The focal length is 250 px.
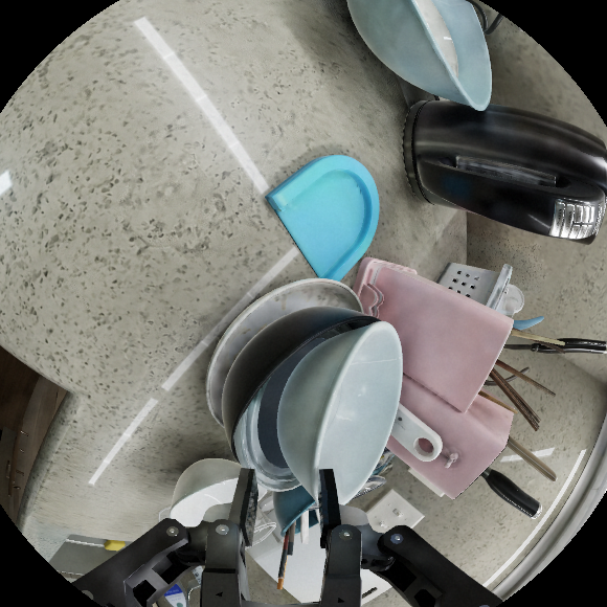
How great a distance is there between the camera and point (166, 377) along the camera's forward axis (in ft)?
0.583

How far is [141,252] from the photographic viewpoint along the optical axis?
0.438ft

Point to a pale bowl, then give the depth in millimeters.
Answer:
[330,381], 125 millimeters

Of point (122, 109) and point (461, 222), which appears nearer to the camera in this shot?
point (122, 109)

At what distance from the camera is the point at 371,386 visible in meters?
0.234

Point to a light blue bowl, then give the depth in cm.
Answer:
(420,58), 10.4 cm

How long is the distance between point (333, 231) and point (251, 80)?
0.151 meters

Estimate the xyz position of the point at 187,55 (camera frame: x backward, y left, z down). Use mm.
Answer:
(-89, 74, -162)

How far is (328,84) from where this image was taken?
15.3cm

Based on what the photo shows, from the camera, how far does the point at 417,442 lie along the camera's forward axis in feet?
0.708

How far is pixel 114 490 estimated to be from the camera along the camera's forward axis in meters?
0.172

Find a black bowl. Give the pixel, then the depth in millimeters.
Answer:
(326, 318), 159 millimeters

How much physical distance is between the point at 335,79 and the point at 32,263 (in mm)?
272

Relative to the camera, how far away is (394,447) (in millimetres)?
250

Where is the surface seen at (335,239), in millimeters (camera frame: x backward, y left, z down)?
(-228, -30, -61)

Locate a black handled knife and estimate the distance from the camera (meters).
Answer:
[506,490], 0.162 meters

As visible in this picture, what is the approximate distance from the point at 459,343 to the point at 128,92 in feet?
1.066

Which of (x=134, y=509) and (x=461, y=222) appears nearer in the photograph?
(x=134, y=509)

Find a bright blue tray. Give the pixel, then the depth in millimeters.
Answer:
[342,192], 210 millimeters

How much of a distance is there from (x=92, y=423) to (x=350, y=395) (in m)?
0.252

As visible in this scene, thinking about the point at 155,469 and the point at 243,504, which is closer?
the point at 243,504

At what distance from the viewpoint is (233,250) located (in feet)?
0.574
